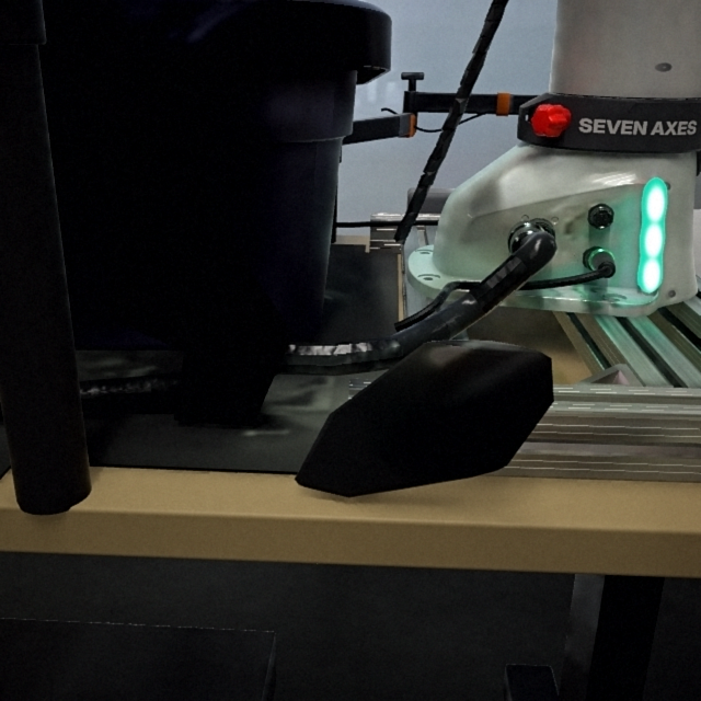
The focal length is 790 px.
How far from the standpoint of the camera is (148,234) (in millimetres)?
444

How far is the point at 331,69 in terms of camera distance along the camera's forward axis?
0.477 metres

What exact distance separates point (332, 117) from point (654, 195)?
22.0 cm

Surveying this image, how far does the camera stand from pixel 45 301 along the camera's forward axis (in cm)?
34.2

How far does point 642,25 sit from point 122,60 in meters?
0.328

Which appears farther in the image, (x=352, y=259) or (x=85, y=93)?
(x=352, y=259)

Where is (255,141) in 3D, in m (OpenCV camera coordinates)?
(-0.059, -0.130, 0.496)

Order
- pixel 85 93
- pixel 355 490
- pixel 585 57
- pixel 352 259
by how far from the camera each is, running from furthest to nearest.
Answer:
pixel 352 259 > pixel 585 57 > pixel 85 93 > pixel 355 490

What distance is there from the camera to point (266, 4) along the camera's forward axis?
0.443 m

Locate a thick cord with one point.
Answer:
[492, 292]

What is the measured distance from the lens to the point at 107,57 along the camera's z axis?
0.447m

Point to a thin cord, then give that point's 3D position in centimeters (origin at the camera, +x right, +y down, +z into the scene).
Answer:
(607, 266), at (16.2, -5.3, 50.1)

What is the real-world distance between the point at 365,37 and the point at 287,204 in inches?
4.48

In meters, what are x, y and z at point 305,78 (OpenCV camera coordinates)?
(-0.028, -0.166, 0.485)

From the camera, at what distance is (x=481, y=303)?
0.493m

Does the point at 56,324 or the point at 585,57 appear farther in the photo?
the point at 585,57

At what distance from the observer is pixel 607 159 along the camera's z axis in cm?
54.3

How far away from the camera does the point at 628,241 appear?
550mm

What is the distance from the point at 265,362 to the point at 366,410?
0.091 meters
